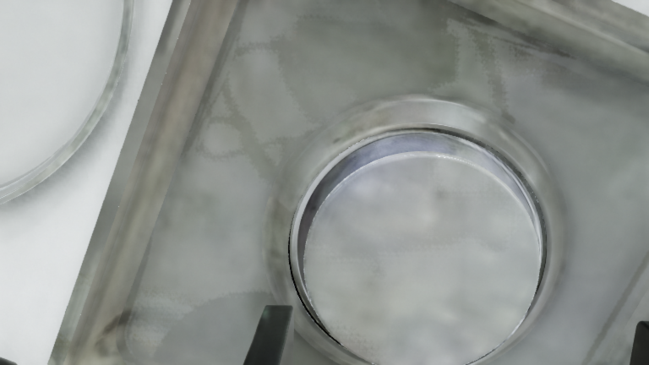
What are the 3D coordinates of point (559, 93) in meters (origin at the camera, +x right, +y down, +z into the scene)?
(0.087, -0.033, 0.220)

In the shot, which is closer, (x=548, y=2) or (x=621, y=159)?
(x=548, y=2)

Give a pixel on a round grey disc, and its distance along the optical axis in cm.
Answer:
(400, 291), 20.4 cm

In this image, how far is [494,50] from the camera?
218mm

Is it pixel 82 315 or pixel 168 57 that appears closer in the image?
pixel 168 57

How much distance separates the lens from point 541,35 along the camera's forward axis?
0.704ft

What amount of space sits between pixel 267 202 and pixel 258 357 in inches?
4.52

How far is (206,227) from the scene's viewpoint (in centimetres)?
23.9

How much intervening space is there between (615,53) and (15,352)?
0.249 meters

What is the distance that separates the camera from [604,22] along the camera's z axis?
193 millimetres

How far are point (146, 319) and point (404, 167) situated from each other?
13.1cm

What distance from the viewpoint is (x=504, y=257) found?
20.0 centimetres

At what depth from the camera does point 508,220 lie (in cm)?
19.8

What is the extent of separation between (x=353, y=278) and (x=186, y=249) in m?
0.076

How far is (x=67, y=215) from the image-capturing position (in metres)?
0.216

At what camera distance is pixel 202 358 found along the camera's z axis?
252mm

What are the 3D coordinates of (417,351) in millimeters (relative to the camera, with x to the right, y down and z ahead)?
(33, 60, 210)
